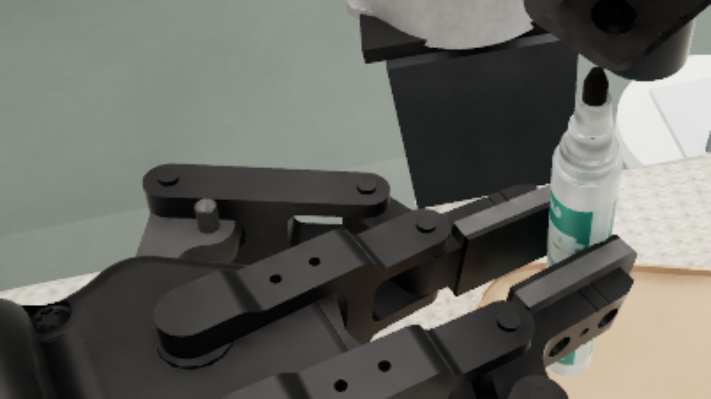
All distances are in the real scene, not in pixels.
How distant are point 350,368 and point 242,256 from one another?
6.2 centimetres

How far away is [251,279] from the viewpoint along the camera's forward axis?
0.142 meters

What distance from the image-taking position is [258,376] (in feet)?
0.435

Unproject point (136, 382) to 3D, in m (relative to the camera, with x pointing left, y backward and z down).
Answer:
(0.040, -0.132, 0.034)

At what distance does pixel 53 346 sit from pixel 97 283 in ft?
0.057

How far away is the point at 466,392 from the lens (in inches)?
5.95

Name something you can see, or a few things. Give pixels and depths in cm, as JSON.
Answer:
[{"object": "marker", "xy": [588, 168], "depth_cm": 14.0}]

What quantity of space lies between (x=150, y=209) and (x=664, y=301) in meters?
0.208

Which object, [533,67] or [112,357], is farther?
[533,67]

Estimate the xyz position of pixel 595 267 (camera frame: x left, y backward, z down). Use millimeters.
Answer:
(-57, -154, 16)

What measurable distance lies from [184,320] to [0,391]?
3.5cm

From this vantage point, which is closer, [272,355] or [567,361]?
[272,355]

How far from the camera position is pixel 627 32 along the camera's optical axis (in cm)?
9.3

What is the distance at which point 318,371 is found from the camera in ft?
0.416

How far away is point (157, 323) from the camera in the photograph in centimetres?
13.1

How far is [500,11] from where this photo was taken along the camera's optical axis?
0.453 m

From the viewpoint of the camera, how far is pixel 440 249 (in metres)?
0.160

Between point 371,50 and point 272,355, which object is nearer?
point 272,355
